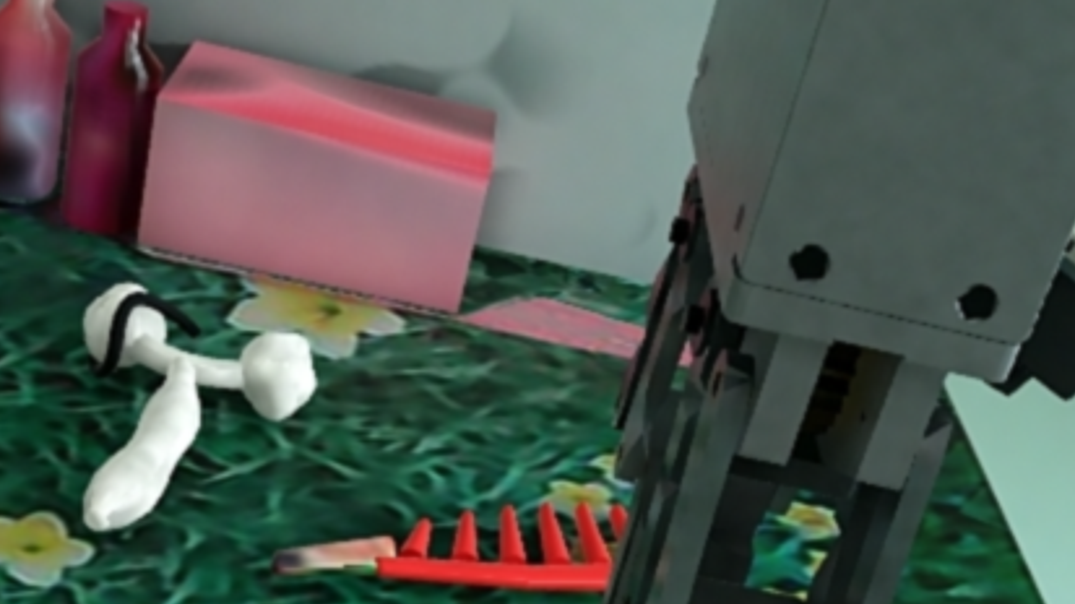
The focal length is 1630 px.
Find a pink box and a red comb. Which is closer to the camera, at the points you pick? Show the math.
Pink box: pixel (378, 201), depth: about 72.3 cm
Red comb: pixel (589, 574), depth: about 57.8 cm
Comparison: 57.8 < 72.3
Answer: red comb
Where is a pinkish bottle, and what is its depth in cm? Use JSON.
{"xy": [37, 105], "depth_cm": 71.9}
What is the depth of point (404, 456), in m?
0.630
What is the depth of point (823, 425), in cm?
24.3
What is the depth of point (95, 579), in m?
0.519
